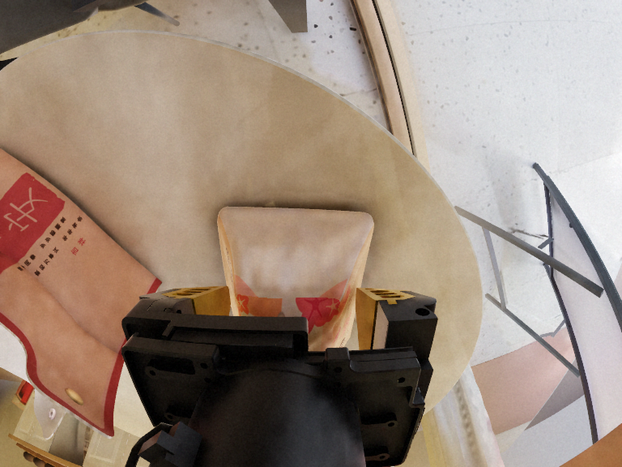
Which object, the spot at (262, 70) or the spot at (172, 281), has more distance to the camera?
the spot at (172, 281)

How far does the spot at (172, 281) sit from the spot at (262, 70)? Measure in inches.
6.4 inches

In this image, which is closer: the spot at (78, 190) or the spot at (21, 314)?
the spot at (21, 314)

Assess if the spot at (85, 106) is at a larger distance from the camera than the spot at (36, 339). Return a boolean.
true

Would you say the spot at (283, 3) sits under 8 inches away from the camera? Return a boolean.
false

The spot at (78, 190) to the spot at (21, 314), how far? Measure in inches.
4.0 inches

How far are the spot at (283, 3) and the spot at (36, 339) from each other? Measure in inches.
15.6 inches

